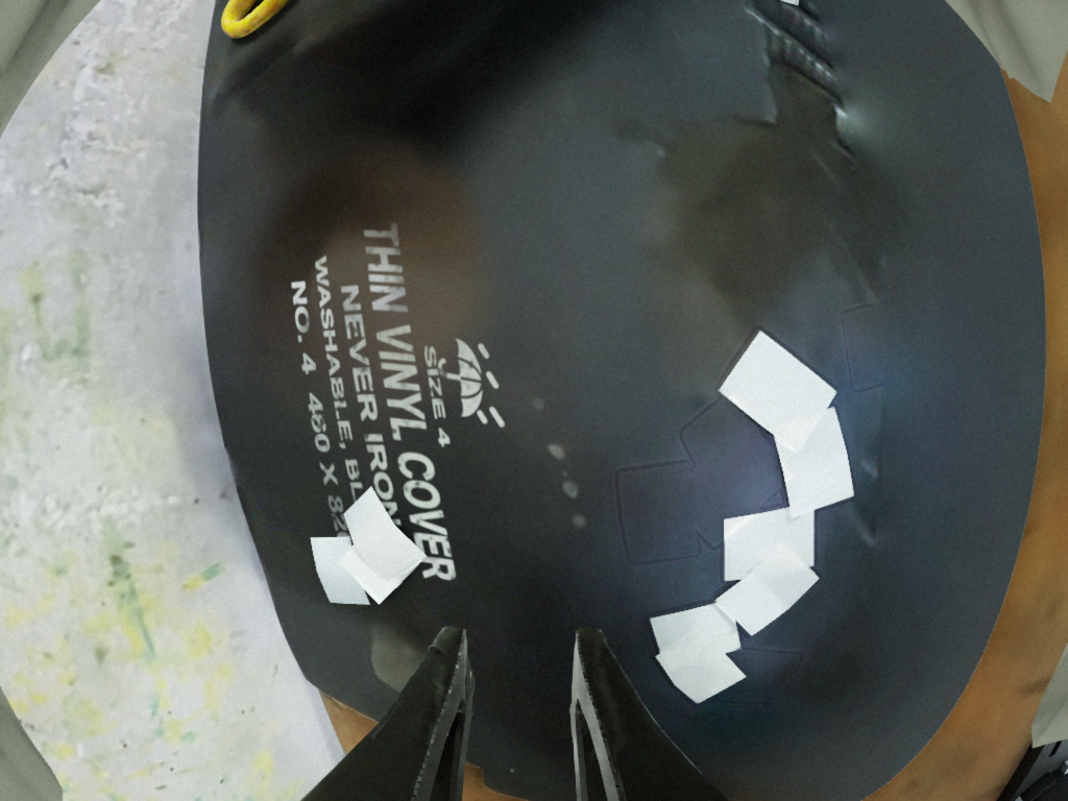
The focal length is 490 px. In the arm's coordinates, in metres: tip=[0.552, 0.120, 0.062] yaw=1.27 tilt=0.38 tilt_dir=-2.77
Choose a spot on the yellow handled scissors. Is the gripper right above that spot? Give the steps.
Yellow handled scissors: pixel (255, 21)
Going straight down, the gripper lands at: (569, 536)
Error right in the image ≈ -0.140 m
Error up in the image ≈ 0.208 m
Image right, in the arm's axes = (cos(yaw), sin(yaw)) = (cos(1.27), sin(1.27)) = (0.296, 0.955)
Image up, in the arm's axes = (-sin(yaw), cos(yaw)) = (-0.955, 0.296)
Move = error right × image right + error up × image up = -0.140 × (0.296, 0.955) + 0.208 × (-0.955, 0.296) = (-0.240, -0.072) m
Target = tip + move = (0.552, 0.120) + (-0.240, -0.072) = (0.312, 0.048) m
Length of the move = √((-0.240)² + (-0.072)²) = 0.251 m
Lined up (within 0.02 m)? 0.251 ≥ 0.02, so no
